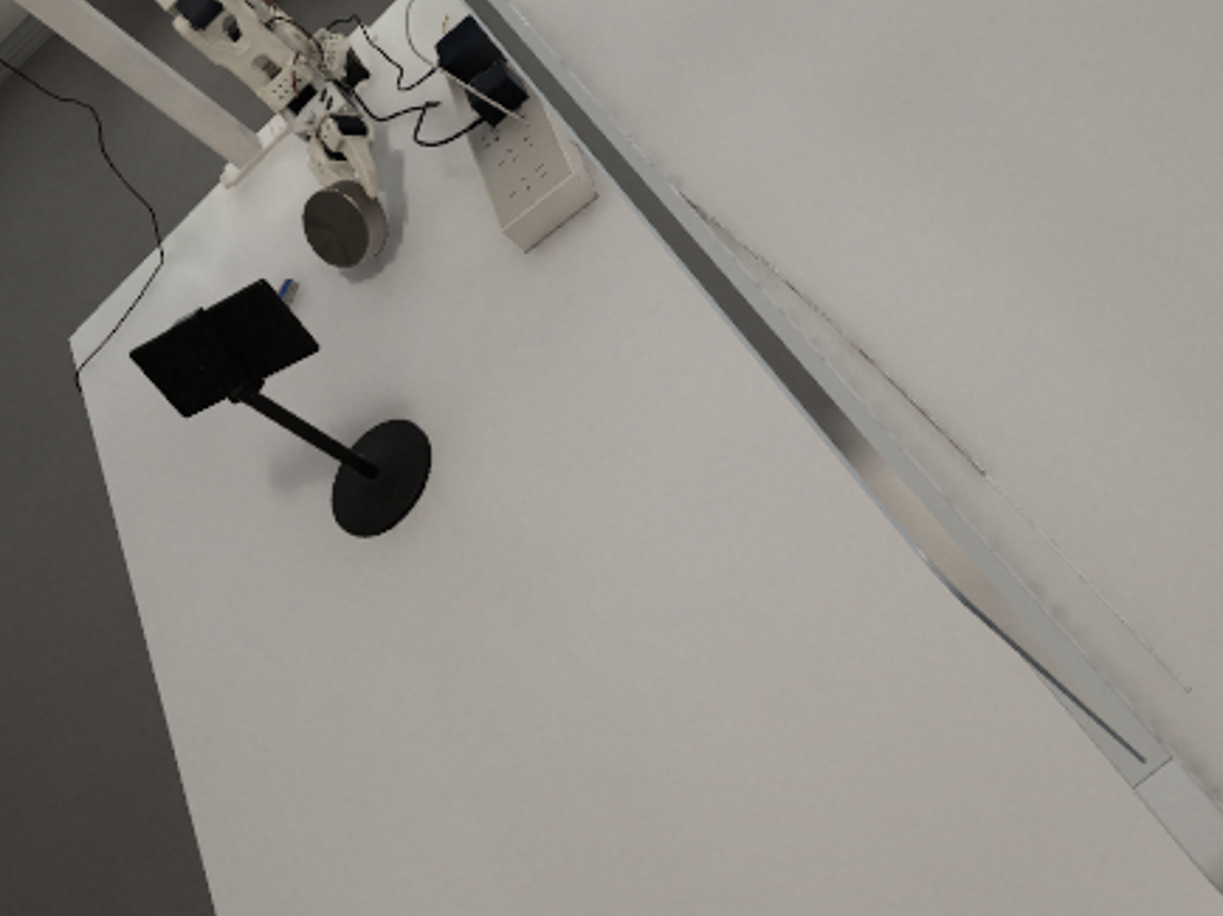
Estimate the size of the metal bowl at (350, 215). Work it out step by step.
Actual span ≈ 8.1 cm
Opposite edges: (309, 242), (382, 205)
Span in the image = sqrt((382 - 309)^2 + (242 - 205)^2) = 82 px
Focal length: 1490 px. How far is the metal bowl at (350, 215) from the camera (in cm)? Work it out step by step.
Distance = focal length * actual span / span in the image = 1490 * 8.1 / 82 = 147.2 cm
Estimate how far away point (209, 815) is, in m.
1.22
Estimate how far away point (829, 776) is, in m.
0.91
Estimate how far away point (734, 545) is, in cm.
102.7
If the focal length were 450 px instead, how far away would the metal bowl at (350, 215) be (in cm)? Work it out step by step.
Distance = focal length * actual span / span in the image = 450 * 8.1 / 82 = 44.5 cm
